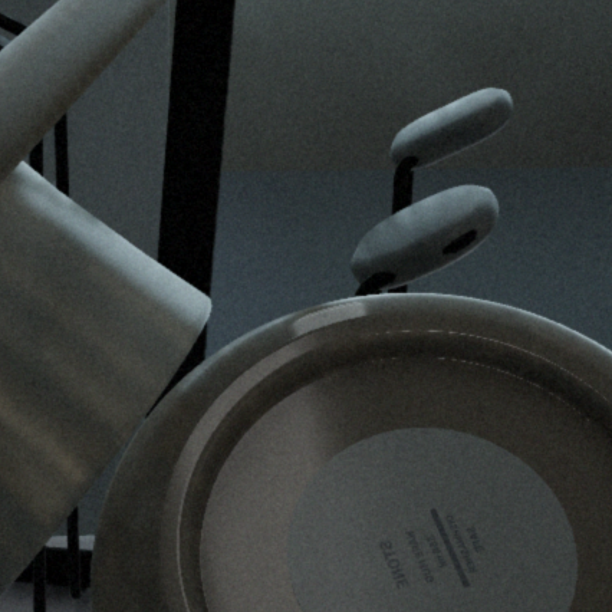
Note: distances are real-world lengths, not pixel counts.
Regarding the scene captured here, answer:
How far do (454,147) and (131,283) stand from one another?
99 millimetres

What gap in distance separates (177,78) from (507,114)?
0.276ft

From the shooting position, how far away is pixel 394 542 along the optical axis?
9.82 inches

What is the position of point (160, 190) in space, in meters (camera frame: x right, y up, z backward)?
(-0.060, 0.047, -0.794)

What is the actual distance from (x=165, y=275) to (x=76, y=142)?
433mm

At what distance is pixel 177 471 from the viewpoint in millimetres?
250

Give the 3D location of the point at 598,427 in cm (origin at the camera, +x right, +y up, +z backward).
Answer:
(3.9, -1.6, -26.0)

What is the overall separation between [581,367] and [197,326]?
0.337ft

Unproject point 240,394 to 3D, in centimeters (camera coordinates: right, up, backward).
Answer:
(-0.9, -1.2, -25.7)

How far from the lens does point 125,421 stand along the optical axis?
328mm

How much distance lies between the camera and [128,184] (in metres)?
0.791

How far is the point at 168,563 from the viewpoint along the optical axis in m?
0.243

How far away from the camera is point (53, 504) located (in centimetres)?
32.3

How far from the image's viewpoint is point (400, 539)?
0.250 m

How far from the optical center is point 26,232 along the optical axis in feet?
1.110

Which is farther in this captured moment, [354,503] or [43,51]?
[43,51]

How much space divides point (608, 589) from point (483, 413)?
0.096 ft

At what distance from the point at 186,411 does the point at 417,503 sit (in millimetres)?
33

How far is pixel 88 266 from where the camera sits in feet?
1.121
